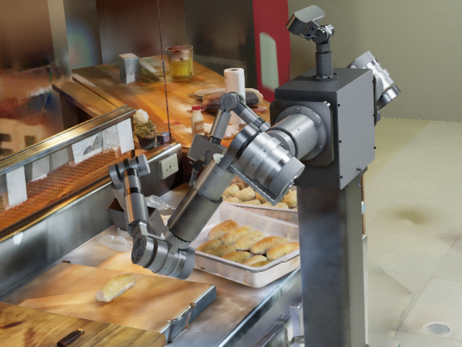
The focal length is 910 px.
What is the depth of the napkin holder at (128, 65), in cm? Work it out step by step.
True size ≈ 17.3 cm
Opposite edges: (128, 53), (131, 84)
Apparent size = sqrt((131 - 128)^2 + (84 - 53)^2) = 31 px
Depth = focal length * true size / apparent size = 910 * 17.3 / 31 = 507.8 cm
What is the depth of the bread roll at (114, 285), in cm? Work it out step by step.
True size ≈ 5.8 cm
Opposite edges: (109, 278), (120, 295)
Apparent size = sqrt((120 - 109)^2 + (295 - 278)^2) = 20 px
Depth = focal length * true size / apparent size = 910 * 5.8 / 20 = 263.9 cm
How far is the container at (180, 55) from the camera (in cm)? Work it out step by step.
True size ≈ 12.8 cm
Opposite edges: (168, 62), (192, 62)
Apparent size = 192 - 168 = 24 px
Depth = focal length * true size / apparent size = 910 * 12.8 / 24 = 485.3 cm
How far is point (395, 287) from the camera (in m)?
4.679
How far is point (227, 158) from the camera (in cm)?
208.0
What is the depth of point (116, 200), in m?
2.583
